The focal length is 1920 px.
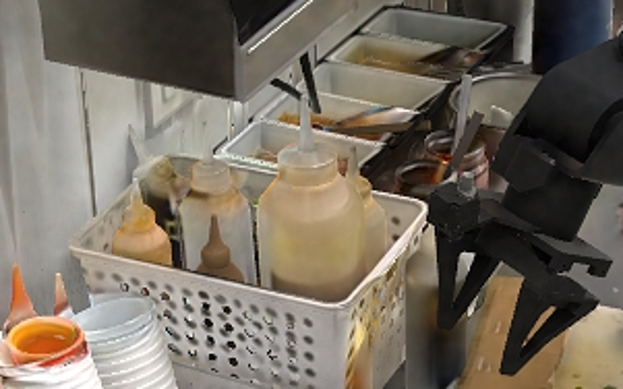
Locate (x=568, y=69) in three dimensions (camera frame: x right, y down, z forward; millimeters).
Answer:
(173, -84, 1293)

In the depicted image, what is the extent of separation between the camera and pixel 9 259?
59.15 inches

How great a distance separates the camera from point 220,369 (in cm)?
152.8

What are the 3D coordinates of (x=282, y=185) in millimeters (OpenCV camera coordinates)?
(-22, -7, 1451)

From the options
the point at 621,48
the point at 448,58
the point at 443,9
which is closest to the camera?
the point at 621,48

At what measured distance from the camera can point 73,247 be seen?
1.521 metres

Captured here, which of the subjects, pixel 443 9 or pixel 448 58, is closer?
pixel 448 58

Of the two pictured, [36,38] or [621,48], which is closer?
[621,48]

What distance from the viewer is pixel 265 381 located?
1513mm

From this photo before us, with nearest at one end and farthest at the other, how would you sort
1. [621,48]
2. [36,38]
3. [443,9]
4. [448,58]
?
[621,48] → [36,38] → [448,58] → [443,9]

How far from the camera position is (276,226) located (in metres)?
1.445

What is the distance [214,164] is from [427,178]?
26.7cm

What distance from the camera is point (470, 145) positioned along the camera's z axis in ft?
5.938

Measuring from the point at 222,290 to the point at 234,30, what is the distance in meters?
0.303

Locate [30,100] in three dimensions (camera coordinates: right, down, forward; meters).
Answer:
(-0.217, -0.073, 1.481)

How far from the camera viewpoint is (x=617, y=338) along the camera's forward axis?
1624 millimetres

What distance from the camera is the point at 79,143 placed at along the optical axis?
5.116 feet

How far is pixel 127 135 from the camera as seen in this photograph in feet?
5.330

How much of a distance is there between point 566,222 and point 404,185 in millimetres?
432

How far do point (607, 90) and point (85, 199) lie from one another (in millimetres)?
501

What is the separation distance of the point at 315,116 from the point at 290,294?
1.478ft

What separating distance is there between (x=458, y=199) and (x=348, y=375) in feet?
0.978

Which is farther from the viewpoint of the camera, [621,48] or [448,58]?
[448,58]
